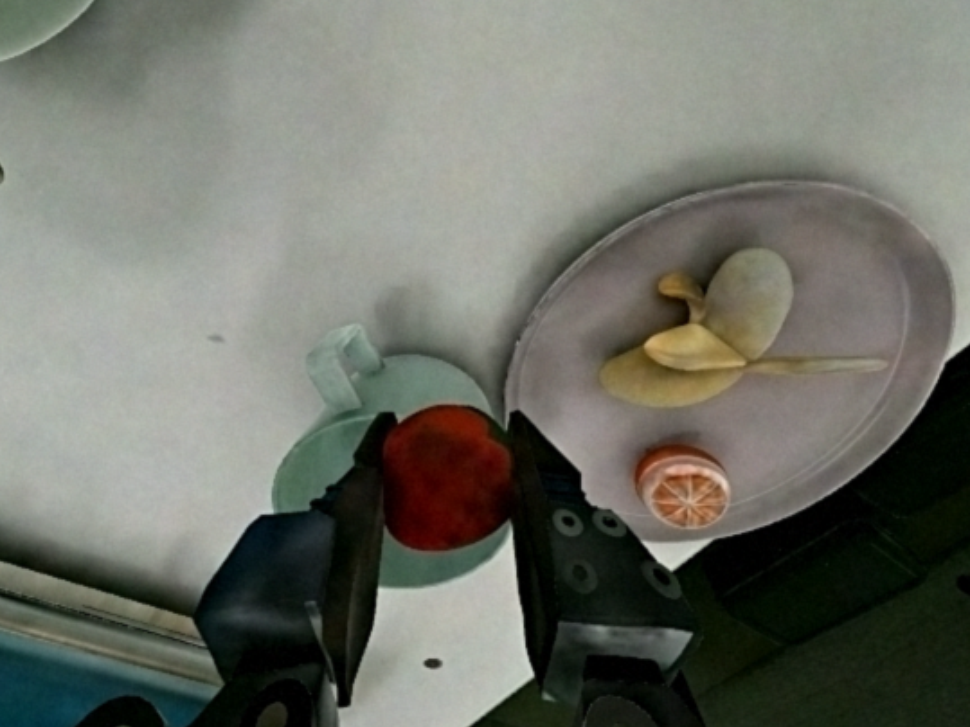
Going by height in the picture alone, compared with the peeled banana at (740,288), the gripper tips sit lower.
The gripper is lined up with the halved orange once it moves 0.140m right and 0.117m down.
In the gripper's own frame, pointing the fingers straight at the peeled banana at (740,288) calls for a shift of 0.148m right and 0.017m up.
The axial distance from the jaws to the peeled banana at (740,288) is 0.087m.
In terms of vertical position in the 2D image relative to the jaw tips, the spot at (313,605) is further down.
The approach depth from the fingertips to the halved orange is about 0.080m.
